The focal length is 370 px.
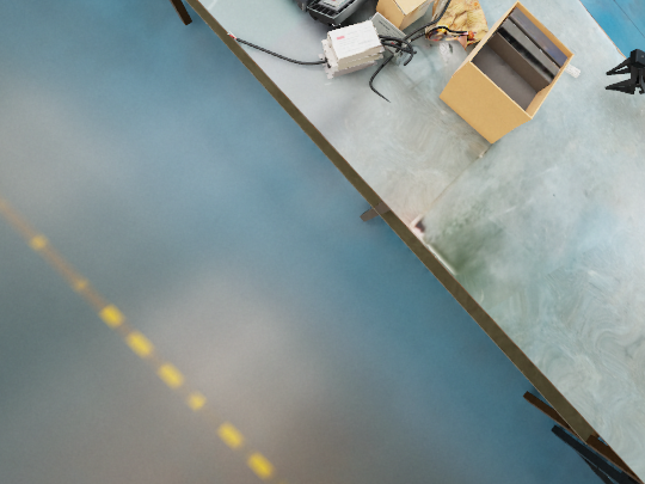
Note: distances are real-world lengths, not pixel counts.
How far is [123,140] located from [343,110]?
124.5 cm

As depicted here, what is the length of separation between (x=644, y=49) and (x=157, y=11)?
2818mm

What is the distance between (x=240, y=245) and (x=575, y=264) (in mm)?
1406

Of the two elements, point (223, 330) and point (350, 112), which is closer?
point (350, 112)

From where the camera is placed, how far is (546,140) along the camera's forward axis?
102.0cm

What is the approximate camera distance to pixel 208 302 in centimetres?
183.3

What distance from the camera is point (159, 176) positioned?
1833 mm

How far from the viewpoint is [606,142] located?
40.27 inches

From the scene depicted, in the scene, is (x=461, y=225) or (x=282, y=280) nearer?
(x=461, y=225)

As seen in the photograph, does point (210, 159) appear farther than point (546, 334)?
Yes

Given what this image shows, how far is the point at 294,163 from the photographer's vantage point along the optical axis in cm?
184.3

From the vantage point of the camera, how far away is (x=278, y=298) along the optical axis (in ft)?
6.028

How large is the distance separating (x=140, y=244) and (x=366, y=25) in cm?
140.2

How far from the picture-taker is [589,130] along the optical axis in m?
1.022

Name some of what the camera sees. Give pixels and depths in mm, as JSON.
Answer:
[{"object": "dark slab", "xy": [559, 59], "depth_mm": 810}, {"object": "patterned cloth bag", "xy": [472, 16], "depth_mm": 999}, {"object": "large cardboard box", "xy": [473, 87], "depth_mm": 860}]

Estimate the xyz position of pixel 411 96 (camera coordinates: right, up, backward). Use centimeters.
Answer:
(26.1, 42.9, -101.4)

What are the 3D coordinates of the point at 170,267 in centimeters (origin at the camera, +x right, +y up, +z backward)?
(-65.2, -9.9, -183.1)

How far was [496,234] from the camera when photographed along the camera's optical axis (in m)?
1.015
